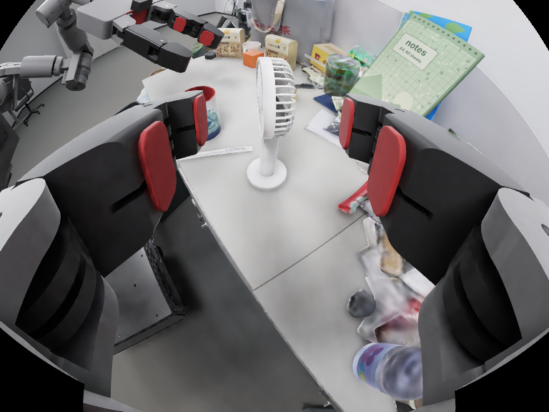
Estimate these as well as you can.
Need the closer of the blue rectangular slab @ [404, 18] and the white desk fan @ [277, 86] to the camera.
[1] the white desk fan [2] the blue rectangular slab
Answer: [1]
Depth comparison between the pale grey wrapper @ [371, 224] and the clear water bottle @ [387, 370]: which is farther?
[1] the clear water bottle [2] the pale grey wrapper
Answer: [2]
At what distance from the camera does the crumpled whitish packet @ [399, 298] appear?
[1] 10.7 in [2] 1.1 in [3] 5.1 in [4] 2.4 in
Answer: [1]
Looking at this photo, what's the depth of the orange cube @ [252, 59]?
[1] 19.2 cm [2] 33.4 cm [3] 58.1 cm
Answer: [3]
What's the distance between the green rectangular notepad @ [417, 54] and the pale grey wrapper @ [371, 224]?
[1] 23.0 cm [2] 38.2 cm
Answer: [2]
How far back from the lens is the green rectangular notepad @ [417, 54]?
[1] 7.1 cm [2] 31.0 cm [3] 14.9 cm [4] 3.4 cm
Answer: [2]
